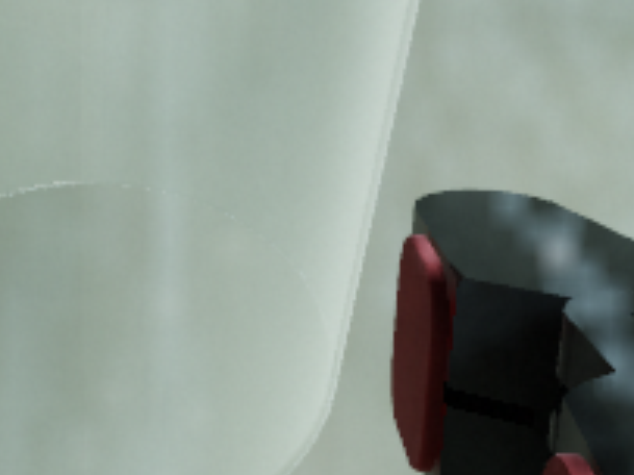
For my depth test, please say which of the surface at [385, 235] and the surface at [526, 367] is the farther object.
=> The surface at [385, 235]
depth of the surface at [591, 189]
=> 18 inches
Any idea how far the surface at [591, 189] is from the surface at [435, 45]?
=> 4 inches
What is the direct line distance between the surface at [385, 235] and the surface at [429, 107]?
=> 3 inches
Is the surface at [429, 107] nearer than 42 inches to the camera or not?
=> Yes
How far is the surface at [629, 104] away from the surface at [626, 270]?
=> 13 inches
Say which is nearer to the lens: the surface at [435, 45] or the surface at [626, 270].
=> The surface at [626, 270]
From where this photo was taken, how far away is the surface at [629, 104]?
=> 19 inches
